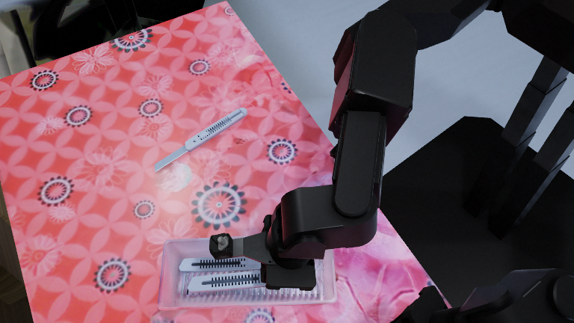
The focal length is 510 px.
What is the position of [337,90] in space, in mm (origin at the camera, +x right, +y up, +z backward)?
(71, 100, -710)

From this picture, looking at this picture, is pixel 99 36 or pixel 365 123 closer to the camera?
pixel 365 123

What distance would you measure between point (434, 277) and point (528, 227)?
0.333m

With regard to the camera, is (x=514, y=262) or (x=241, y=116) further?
(x=514, y=262)

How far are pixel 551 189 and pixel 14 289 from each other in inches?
59.67

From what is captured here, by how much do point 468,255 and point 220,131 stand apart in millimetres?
832

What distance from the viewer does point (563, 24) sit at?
0.805 m

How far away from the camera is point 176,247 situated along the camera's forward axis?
2.792 ft

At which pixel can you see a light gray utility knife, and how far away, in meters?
(226, 282), 0.747 meters

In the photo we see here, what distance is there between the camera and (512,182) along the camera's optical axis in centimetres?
156.7

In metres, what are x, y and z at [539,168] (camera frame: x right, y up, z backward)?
(0.593, -0.017, -1.187)

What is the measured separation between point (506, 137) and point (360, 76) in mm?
739

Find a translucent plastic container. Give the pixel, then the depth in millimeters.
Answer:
(174, 294), 835 millimeters

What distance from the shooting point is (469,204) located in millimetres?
1486

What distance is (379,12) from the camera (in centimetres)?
69.9

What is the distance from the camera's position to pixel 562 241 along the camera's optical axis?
1.451 meters

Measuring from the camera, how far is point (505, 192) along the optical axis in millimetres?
1548

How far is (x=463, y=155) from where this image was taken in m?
1.632

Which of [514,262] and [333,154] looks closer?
[333,154]
